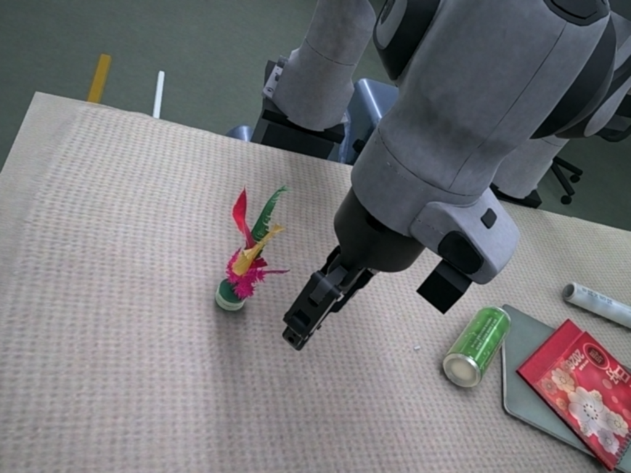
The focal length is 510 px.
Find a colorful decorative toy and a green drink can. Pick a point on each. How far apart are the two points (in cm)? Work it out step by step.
Colorful decorative toy: at (236, 289), depth ≈ 62.7 cm
Green drink can: at (469, 351), depth ≈ 69.2 cm
Offset across the image ≈ 31.9 cm
Depth offset = 69.2 − 62.7 = 6.5 cm
Distance = √(offset across the image² + depth offset²) = √(31.9² + 6.5²) = 32.6 cm
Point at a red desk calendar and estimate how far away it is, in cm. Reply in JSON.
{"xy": [581, 373], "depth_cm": 80.1}
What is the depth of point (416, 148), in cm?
31.8
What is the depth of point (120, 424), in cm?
50.9
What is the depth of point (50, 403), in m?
0.498
